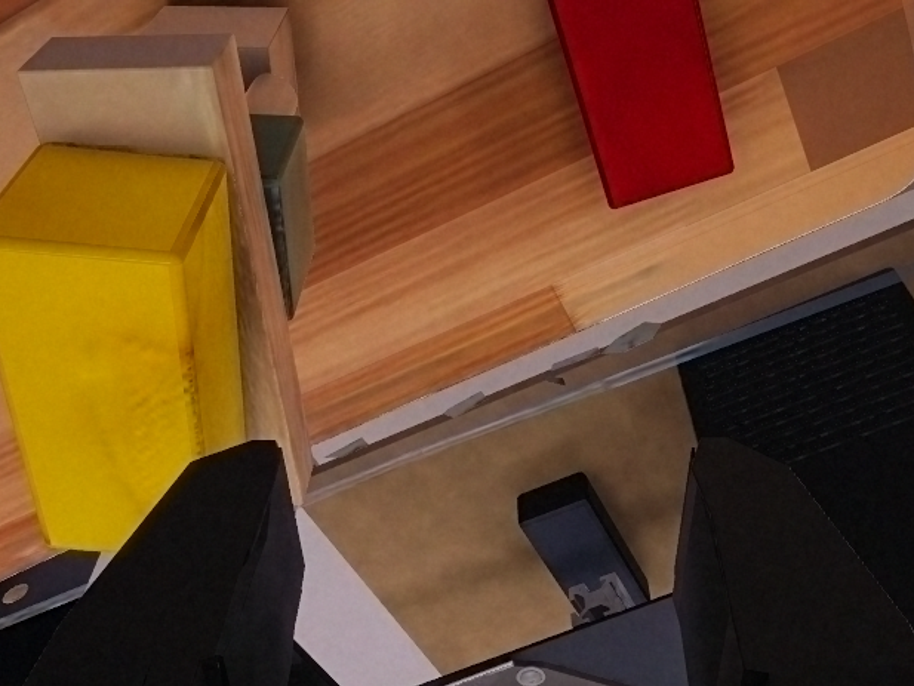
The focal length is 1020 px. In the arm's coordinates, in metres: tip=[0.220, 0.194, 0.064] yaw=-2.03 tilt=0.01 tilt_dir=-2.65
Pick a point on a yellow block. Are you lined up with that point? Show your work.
Yellow block: pixel (62, 285)
Where the gripper would land: (486, 87)
Error right in the image ≈ -0.057 m
Error up in the image ≈ 0.018 m, after correcting for the viewing angle (in raw pixels, the point is below the landing spot)
Image right, in the arm's axes = (cos(yaw), sin(yaw)) = (cos(-2.03), sin(-2.03)) = (-0.443, -0.896)
Image up, in the arm's axes = (-sin(yaw), cos(yaw)) = (0.896, -0.443)
Move = error right · image right + error up · image up = -0.057 · (-0.443, -0.896) + 0.018 · (0.896, -0.443) = (0.041, 0.043) m
Target = tip + move = (0.220, 0.194) + (0.041, 0.043) = (0.261, 0.237) m
Distance to move = √(0.041² + 0.043²) = 0.059 m
Lined up (within 0.02 m)? 0.059 ≥ 0.02, so no
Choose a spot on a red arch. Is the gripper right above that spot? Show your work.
Red arch: pixel (612, 71)
Where the gripper would land: (486, 87)
Error right in the image ≈ 0.027 m
Error up in the image ≈ 0.013 m
Image right, in the arm's axes = (cos(yaw), sin(yaw)) = (cos(-2.03), sin(-2.03)) = (-0.443, -0.896)
Image up, in the arm's axes = (-sin(yaw), cos(yaw)) = (0.896, -0.443)
Move = error right · image right + error up · image up = 0.027 · (-0.443, -0.896) + 0.013 · (0.896, -0.443) = (0.000, -0.030) m
Target = tip + move = (0.220, 0.194) + (0.000, -0.030) = (0.220, 0.164) m
Distance to move = √(0.000² + (-0.030)²) = 0.030 m
Lined up (within 0.02 m)? 0.030 ≥ 0.02, so no
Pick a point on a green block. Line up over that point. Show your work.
Green block: pixel (291, 220)
Where the gripper would land: (486, 87)
Error right in the image ≈ -0.036 m
Error up in the image ≈ 0.002 m
Image right, in the arm's axes = (cos(yaw), sin(yaw)) = (cos(-2.03), sin(-2.03)) = (-0.443, -0.896)
Image up, in the arm's axes = (-sin(yaw), cos(yaw)) = (0.896, -0.443)
Move = error right · image right + error up · image up = -0.036 · (-0.443, -0.896) + 0.002 · (0.896, -0.443) = (0.018, 0.031) m
Target = tip + move = (0.220, 0.194) + (0.018, 0.031) = (0.238, 0.225) m
Distance to move = √(0.018² + 0.031²) = 0.036 m
Lined up to begin with (within 0.02 m)? 0.036 ≥ 0.02, so no
